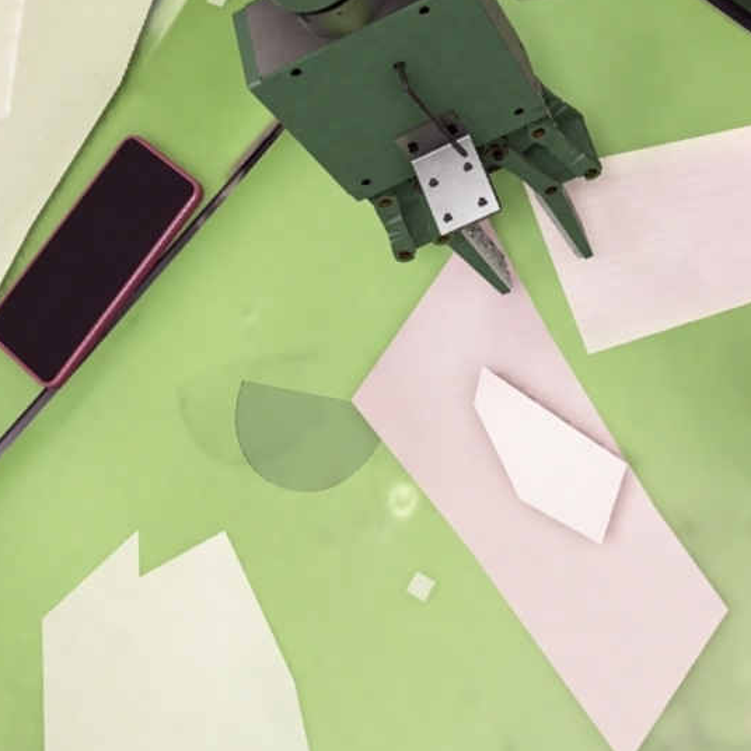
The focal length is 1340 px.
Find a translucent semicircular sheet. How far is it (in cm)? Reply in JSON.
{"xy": [282, 449], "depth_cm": 75.2}
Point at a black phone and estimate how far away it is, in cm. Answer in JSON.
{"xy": [48, 348], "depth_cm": 81.8}
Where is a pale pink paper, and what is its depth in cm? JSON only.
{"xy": [596, 545], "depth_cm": 68.1}
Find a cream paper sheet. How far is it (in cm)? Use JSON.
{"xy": [202, 702], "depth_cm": 72.6}
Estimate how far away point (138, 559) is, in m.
0.763
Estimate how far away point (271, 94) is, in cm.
50.9
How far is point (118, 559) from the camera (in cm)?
76.7
